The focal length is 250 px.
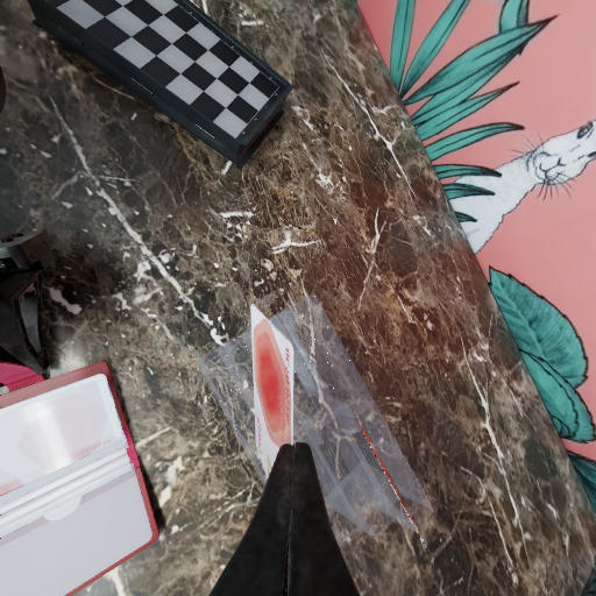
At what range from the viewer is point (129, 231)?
0.825 feet

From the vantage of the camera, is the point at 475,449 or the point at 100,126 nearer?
the point at 100,126

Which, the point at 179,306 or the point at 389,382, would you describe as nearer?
the point at 179,306

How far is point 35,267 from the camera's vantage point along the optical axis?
0.548ft

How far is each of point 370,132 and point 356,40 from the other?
0.200 meters

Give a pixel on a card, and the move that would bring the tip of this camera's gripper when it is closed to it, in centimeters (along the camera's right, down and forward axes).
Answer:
(278, 377), offset (-0.4, -2.8, 0.3)

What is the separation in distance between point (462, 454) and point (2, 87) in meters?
0.527

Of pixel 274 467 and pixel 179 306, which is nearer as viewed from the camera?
pixel 274 467

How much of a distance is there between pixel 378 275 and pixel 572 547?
0.514 meters

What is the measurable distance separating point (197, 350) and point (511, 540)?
0.493 metres

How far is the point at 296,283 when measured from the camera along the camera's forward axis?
306 millimetres

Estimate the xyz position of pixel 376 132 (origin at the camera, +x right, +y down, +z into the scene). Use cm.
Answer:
(13.3, -28.0, 41.8)

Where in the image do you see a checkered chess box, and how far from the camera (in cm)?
[167, 42], 26.9 cm

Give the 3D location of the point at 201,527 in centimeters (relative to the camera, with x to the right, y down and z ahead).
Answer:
(-8.6, 20.6, 22.2)

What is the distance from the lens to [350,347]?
31.4cm

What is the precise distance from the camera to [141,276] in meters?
0.247

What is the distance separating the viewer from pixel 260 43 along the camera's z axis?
36.8 cm

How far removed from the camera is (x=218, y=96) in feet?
0.913

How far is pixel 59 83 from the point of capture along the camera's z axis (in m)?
0.257
